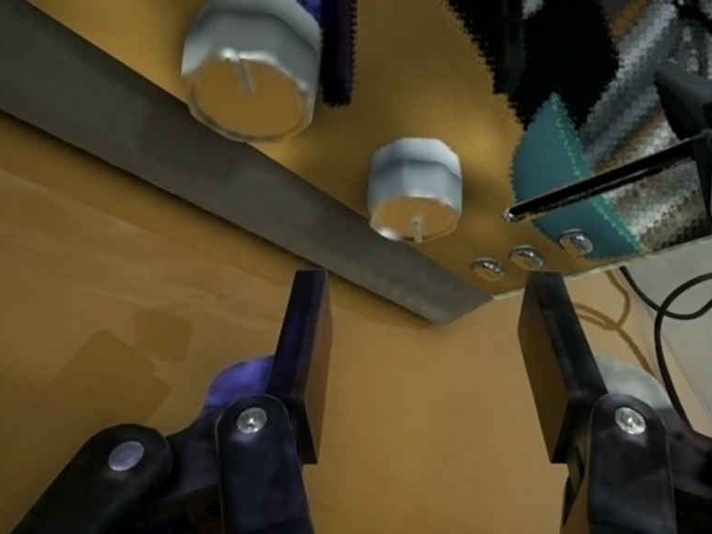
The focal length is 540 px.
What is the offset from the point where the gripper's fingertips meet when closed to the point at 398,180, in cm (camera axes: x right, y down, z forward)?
(-0.6, -2.9, 1.0)

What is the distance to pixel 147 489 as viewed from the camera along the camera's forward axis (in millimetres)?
83

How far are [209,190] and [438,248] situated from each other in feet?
0.260

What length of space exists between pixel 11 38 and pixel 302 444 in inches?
3.86

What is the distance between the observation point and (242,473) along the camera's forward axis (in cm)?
8.1

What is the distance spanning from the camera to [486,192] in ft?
0.511

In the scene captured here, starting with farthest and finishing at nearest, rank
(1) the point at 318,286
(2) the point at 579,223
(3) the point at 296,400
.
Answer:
1. (2) the point at 579,223
2. (1) the point at 318,286
3. (3) the point at 296,400

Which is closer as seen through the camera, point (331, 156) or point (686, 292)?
point (331, 156)

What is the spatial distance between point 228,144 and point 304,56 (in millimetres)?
41

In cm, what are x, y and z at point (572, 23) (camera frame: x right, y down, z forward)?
(4.3, -4.8, 10.3)

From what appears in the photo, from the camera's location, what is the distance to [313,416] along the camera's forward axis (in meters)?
0.106

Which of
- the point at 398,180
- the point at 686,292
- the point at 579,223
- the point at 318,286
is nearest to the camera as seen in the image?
the point at 318,286

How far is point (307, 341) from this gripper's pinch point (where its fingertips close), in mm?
37

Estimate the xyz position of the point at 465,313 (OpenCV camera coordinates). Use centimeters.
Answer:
(4.9, 2.1, 23.9)

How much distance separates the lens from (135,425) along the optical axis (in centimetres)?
9.1

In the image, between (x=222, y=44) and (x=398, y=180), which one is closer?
(x=222, y=44)

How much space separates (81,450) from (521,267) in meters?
0.153

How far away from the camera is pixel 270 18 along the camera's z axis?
10.4cm

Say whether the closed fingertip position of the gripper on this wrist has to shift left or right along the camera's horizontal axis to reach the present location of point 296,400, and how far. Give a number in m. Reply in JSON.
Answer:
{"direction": "left", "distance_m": 0.028}

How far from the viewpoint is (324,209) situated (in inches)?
6.56

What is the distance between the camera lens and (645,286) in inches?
25.13

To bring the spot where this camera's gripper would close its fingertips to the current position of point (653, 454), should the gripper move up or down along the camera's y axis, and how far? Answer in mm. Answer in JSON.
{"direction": "down", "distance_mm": 22}

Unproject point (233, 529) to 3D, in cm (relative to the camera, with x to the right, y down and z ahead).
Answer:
(-1.7, 3.6, 7.5)

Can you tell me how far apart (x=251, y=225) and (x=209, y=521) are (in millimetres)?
94

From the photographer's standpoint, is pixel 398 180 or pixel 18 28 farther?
pixel 398 180

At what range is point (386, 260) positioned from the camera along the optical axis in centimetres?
19.5

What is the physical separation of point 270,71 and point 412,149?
47 millimetres
